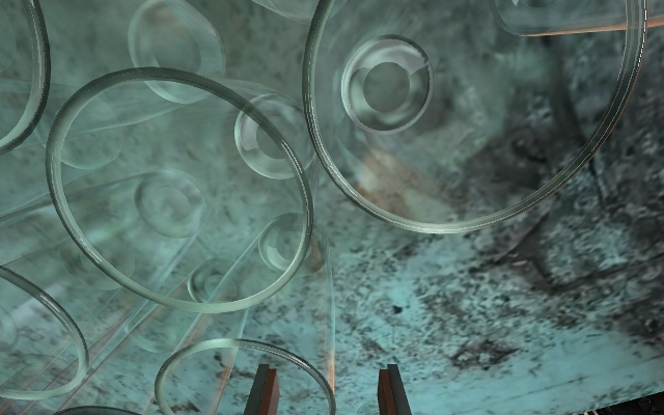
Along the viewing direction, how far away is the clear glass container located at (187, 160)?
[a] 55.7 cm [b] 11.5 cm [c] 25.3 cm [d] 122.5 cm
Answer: b
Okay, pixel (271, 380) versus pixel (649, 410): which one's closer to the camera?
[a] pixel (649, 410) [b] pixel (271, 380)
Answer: b
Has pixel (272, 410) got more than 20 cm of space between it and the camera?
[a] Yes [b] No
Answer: b
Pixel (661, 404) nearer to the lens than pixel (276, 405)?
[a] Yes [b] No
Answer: b
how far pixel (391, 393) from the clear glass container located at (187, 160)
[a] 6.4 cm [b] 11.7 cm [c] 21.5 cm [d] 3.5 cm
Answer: b
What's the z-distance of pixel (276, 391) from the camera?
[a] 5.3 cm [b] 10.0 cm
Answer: b
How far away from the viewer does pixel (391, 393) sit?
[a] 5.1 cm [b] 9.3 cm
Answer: b
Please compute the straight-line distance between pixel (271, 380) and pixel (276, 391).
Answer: 0.7 cm
